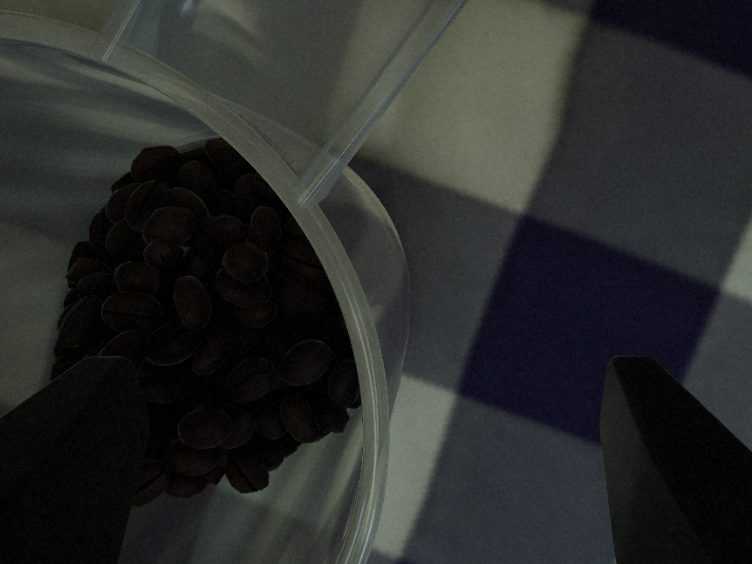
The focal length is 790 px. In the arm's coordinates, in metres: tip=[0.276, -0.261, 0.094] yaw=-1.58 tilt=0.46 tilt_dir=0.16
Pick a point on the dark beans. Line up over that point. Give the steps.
Dark beans: at (208, 292)
Spot straight below the gripper: (378, 385)
Offset right in the image ≈ -0.039 m
Offset up in the image ≈ 0.001 m
Image right, in the arm's axes = (cos(yaw), sin(yaw)) = (cos(-1.58), sin(-1.58)) = (-0.009, -1.000)
Image up, in the arm's axes = (-sin(yaw), cos(yaw)) = (1.000, -0.009)
Move = offset right * image right + offset up * image up = -0.039 * (-0.009, -1.000) + 0.001 * (1.000, -0.009) = (0.001, 0.039) m
Goal = tip + move = (0.276, -0.261) + (0.001, 0.039) = (0.277, -0.222) m
Distance to move = sqrt(0.001^2 + 0.039^2) = 0.039 m
Lined up already (within 0.02 m)? 0.039 >= 0.02, so no
